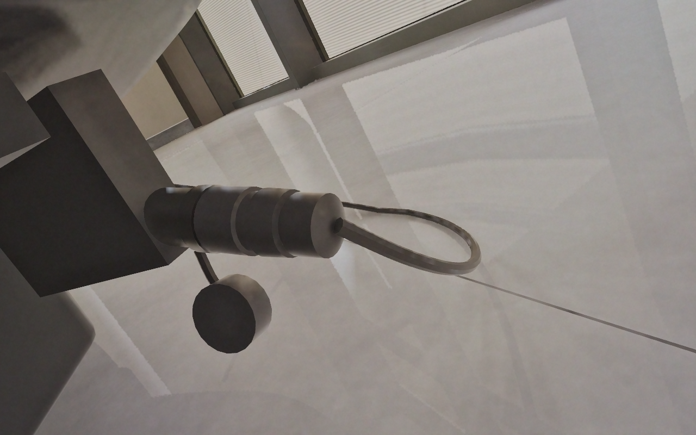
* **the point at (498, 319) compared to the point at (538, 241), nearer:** The point at (498, 319).
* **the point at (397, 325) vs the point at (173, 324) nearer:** The point at (397, 325).
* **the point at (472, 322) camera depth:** 206 mm.
